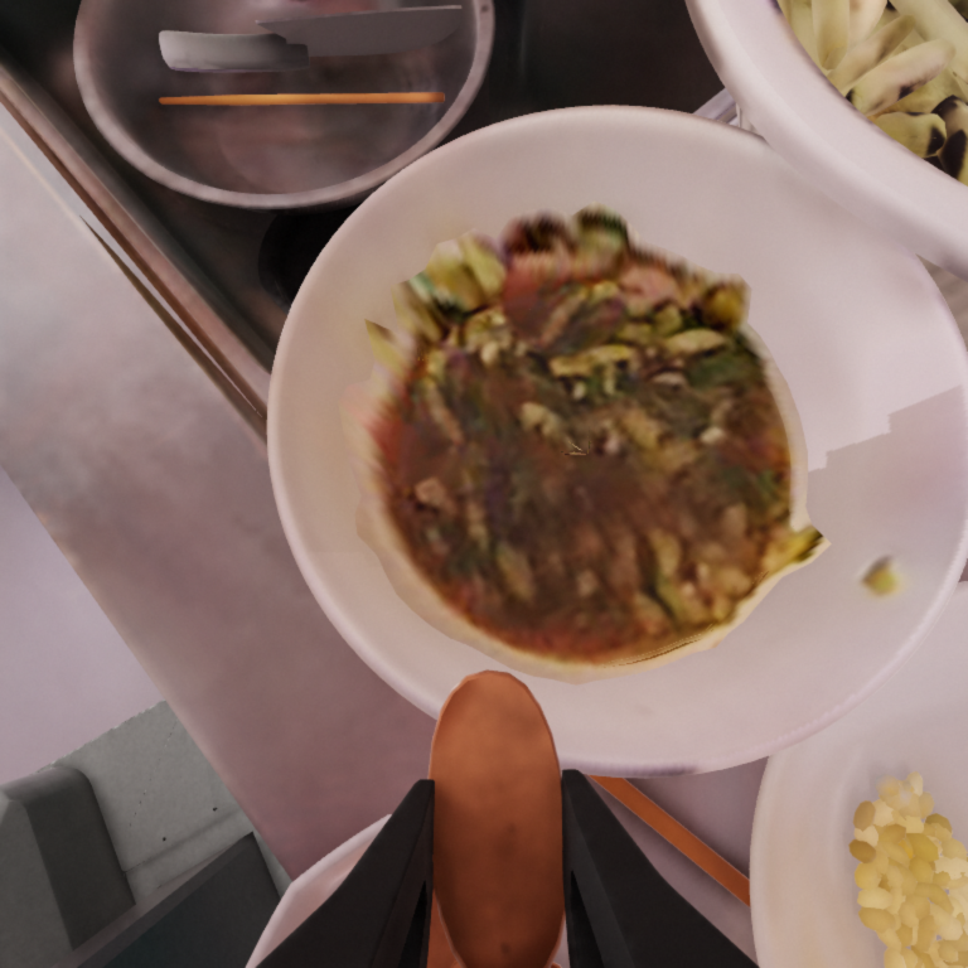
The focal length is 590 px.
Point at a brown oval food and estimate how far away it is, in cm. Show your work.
Pixel: (504, 871)
Edges: (433, 820), (561, 817)
Size in pixels = sqrt((561 - 433)^2 + (820 - 817)^2) = 128 px
True size ≈ 2.2 cm
Distance = focal length * true size / size in pixels = 590 * 2.2 / 128 = 10.1 cm
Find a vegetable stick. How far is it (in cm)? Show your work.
Pixel: (880, 95)
Edges: (892, 57), (913, 91)
Size in pixels = sqrt((913 - 892)^2 + (91 - 57)^2) = 40 px
True size ≈ 1.2 cm
Distance = focal length * true size / size in pixels = 590 * 1.2 / 40 = 17.7 cm
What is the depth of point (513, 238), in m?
0.201
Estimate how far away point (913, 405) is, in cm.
16.0
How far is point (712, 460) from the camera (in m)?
0.199
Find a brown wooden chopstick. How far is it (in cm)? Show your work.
Pixel: (300, 100)
Edges: (159, 101), (444, 97)
Size in pixels = sqrt((444 - 159)^2 + (101 - 97)^2) = 285 px
True size ≈ 24.4 cm
Distance = focal length * true size / size in pixels = 590 * 24.4 / 285 = 50.5 cm
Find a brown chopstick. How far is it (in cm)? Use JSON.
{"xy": [696, 853], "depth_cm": 19.8}
